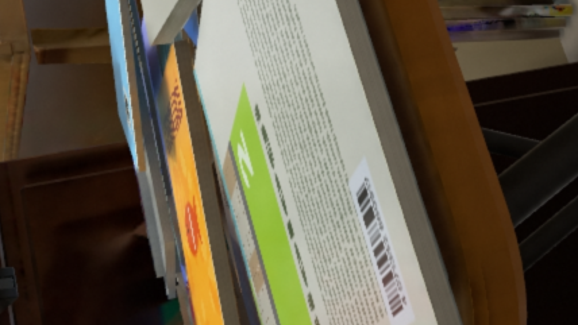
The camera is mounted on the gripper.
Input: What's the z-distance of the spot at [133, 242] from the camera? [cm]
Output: 102.8 centimetres
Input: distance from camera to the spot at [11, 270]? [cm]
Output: 87.4 centimetres
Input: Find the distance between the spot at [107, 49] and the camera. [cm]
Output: 113.2 centimetres
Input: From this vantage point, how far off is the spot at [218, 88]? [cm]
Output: 39.7 centimetres
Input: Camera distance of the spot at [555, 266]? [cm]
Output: 106.0 centimetres
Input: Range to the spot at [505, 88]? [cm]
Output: 114.5 centimetres
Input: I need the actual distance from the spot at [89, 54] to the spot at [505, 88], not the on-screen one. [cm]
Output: 46.0 centimetres
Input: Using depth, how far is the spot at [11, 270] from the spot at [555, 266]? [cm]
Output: 54.2 centimetres
